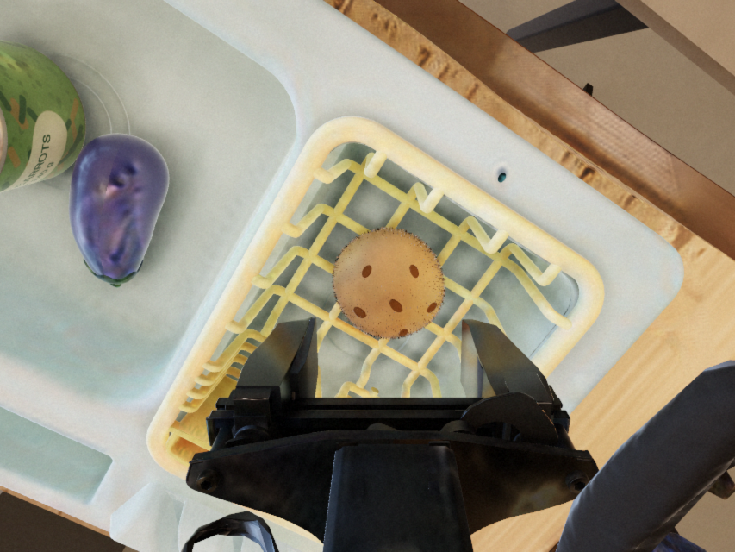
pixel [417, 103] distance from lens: 18.6cm
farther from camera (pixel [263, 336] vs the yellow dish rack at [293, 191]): Pixel [263, 336]
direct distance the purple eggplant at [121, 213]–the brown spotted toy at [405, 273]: 12.5cm
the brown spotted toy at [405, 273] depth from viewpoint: 22.8cm
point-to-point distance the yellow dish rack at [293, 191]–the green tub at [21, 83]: 11.8cm
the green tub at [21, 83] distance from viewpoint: 20.6cm
